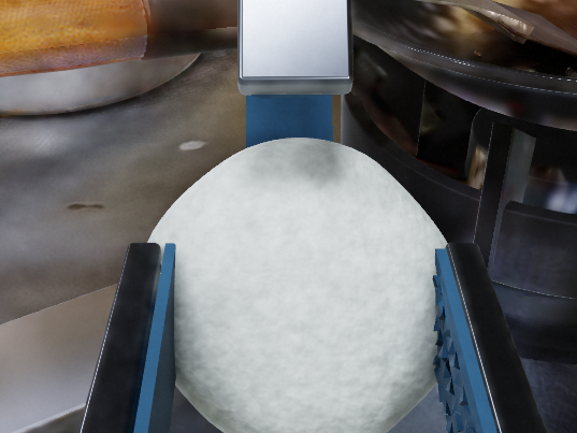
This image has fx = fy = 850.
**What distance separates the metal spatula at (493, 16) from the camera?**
About 45.6 cm

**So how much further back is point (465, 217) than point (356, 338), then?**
About 29.3 cm

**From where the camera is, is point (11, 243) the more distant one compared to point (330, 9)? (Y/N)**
Y

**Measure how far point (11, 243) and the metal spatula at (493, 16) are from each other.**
About 34.5 cm

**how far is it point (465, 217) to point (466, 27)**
About 14.5 cm

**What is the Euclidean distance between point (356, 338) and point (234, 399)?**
About 2.4 cm

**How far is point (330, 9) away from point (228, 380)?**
About 6.7 cm

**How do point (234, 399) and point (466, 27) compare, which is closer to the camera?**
Point (234, 399)

